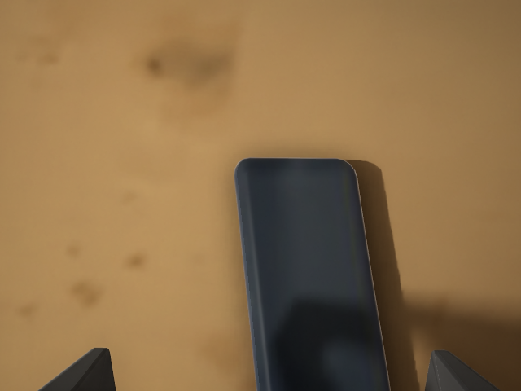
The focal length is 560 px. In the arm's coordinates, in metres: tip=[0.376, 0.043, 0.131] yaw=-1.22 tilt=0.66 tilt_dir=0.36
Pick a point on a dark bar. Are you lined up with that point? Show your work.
Dark bar: at (294, 263)
Spot straight below the gripper: (270, 354)
Offset right in the picture ≈ 0.007 m
Offset up in the picture ≈ 0.024 m
Picture right, in the arm's axes = (cos(yaw), sin(yaw)) = (cos(-1.22), sin(-1.22)) = (0.344, -0.939)
Picture up, in the arm's axes = (-sin(yaw), cos(yaw)) = (0.939, 0.344)
Move = offset right × picture right + offset up × picture up = 0.007 × (0.344, -0.939) + 0.024 × (0.939, 0.344) = (0.025, 0.002) m
Goal = tip + move = (0.376, 0.043) + (0.025, 0.002) = (0.401, 0.045) m
Length of the move = √(0.025² + 0.002²) = 0.025 m
Lined up (within 0.02 m)? 0.025 ≥ 0.02, so no
